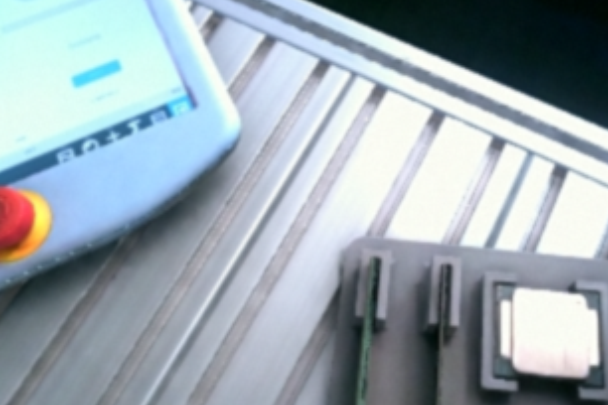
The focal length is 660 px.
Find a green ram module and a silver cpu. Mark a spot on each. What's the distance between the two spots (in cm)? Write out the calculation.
Green ram module: pixel (370, 290), depth ≈ 32.9 cm
Silver cpu: pixel (533, 344), depth ≈ 32.9 cm
Gap across the image ≈ 8.5 cm
Depth gap = 32.9 − 32.9 = 0.0 cm
Distance = √(gap across the image² + depth gap²) = √(8.5² + 0.0²) = 8.5 cm
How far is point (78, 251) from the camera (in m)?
0.333
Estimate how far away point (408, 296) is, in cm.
35.2
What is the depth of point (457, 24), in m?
1.454
